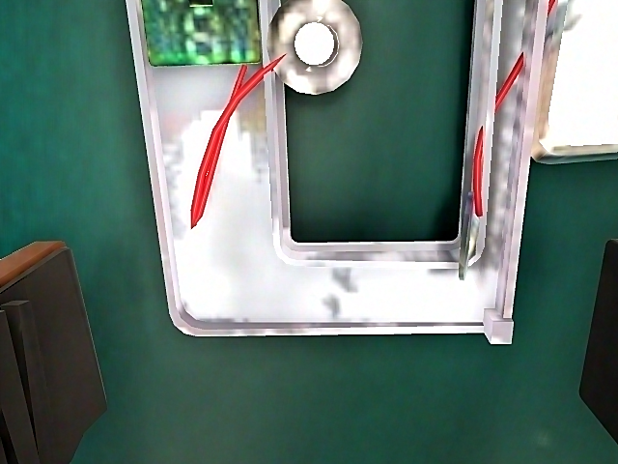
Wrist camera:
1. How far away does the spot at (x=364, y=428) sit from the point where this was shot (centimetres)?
10.6 cm
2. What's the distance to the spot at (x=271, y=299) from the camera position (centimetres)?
9.1 cm
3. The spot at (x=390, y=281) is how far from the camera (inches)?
3.5 in
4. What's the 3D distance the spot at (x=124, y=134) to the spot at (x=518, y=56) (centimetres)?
6.9 cm
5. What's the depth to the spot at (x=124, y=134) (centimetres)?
8.5 cm
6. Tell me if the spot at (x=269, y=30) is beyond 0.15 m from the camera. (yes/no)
no
